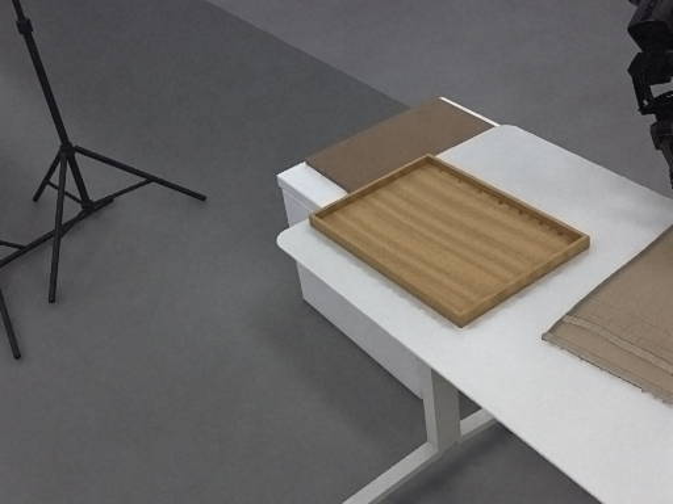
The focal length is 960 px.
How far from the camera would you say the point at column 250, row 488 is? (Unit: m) 2.34 metres
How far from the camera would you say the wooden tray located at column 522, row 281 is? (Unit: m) 1.58 metres
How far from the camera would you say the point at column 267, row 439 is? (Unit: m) 2.47 metres
